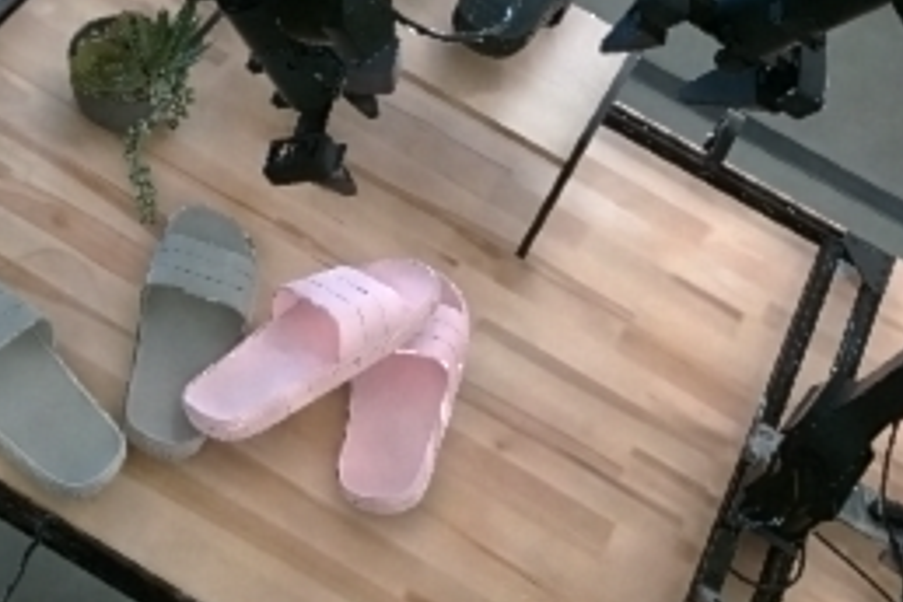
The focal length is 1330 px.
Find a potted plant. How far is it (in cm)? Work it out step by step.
Pixel: (106, 82)
Edge pixels: (70, 83), (199, 61)
Apparent size = sqrt((199 - 70)**2 + (83 - 61)**2) = 131 px
Real size ~ 12.2 cm
Depth = focal length * real size / apparent size = 1330 * 12.2 / 131 = 123.9 cm
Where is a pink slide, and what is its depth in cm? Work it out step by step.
Pixel: (379, 309)
Edge pixels: (185, 411), (424, 266)
Apparent size = sqrt((424 - 185)**2 + (411 - 266)**2) = 280 px
Real size ~ 25.2 cm
Depth = focal length * real size / apparent size = 1330 * 25.2 / 280 = 119.7 cm
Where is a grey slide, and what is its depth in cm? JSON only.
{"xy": [82, 449], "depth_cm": 109.4}
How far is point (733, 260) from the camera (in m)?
1.394
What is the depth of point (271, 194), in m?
1.304
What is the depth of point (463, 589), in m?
1.132
